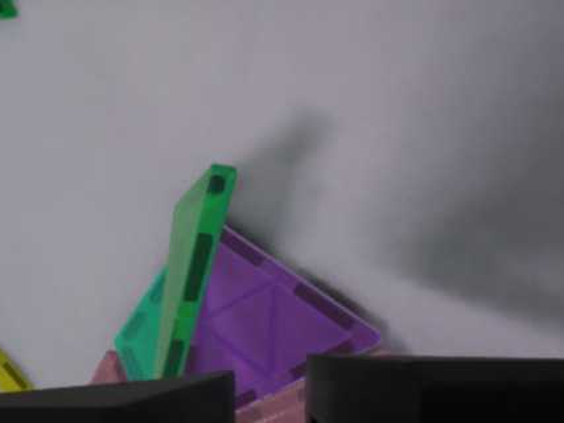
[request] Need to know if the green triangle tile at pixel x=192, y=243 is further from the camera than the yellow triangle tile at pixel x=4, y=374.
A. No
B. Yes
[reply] A
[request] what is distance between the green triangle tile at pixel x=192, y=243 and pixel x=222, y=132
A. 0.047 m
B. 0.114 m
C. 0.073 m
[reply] A
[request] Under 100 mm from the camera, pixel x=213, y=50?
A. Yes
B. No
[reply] B
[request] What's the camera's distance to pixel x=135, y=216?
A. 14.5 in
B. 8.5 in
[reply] B
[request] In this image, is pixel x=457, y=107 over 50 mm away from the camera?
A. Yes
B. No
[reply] A
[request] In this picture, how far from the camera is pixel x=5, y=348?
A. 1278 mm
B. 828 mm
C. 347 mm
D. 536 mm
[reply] C
